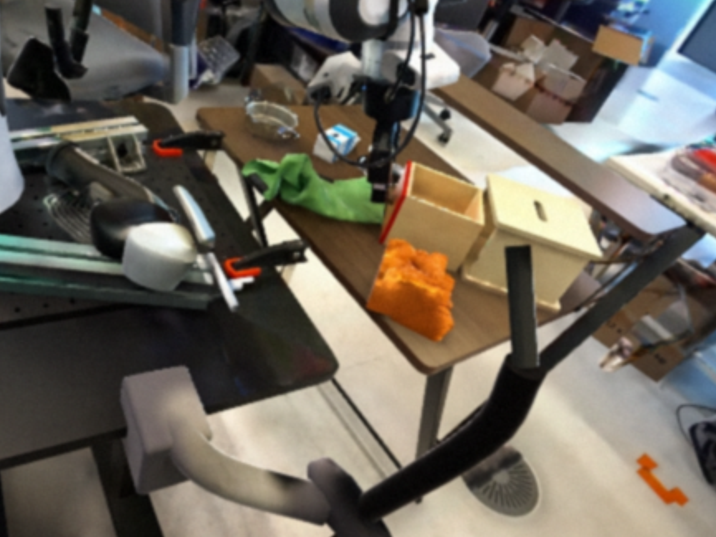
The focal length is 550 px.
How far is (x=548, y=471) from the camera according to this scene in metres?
1.563

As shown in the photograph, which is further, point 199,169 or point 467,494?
point 467,494

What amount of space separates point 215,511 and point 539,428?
98.7 cm

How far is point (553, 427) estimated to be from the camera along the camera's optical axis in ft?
5.583

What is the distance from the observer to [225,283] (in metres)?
0.508

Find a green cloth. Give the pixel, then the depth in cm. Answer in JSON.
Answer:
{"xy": [267, 174], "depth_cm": 86.8}

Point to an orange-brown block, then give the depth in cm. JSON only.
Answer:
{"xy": [420, 309], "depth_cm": 68.2}

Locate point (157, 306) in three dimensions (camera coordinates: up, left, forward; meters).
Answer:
(-0.041, 0.217, 0.576)

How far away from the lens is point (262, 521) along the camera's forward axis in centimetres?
116.9

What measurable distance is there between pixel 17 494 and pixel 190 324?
0.781 meters

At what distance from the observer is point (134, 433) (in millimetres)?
442

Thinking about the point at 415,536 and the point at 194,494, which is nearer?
the point at 194,494

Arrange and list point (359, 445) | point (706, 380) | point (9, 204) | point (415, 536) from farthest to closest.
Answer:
point (706, 380)
point (359, 445)
point (415, 536)
point (9, 204)

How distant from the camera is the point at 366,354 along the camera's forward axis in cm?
166.3

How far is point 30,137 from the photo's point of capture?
640 mm

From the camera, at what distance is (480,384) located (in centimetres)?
173.5

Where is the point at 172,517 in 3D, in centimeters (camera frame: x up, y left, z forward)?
(-52.1, 38.6, 110.5)

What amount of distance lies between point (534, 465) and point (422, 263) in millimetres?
1083

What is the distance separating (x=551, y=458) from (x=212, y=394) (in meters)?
1.342

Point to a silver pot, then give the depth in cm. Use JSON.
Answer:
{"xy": [276, 123], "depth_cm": 101.9}
